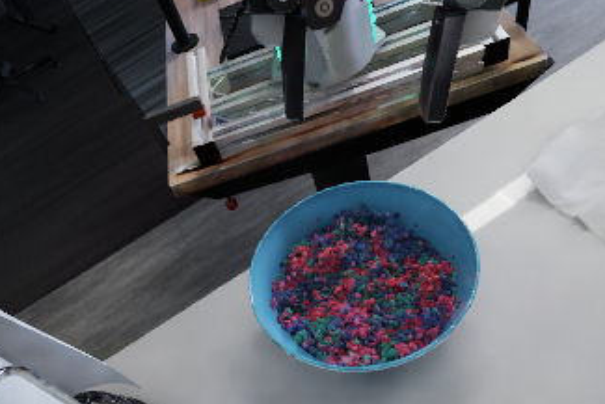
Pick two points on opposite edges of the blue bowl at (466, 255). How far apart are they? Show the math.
True span ≈ 17.6 cm
Opposite edges: (249, 276), (479, 276)
Span in the image = 479 - 249 = 230 px
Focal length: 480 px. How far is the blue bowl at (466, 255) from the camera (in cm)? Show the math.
Distance from the camera = focal length · true span / span in the image = 480 · 17.6 / 230 = 36.7 cm
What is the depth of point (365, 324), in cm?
36.8
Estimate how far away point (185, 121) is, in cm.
91.1
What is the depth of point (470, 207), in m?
0.453
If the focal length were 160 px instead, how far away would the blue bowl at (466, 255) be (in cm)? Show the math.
Distance from the camera = focal length · true span / span in the image = 160 · 17.6 / 230 = 12.2 cm
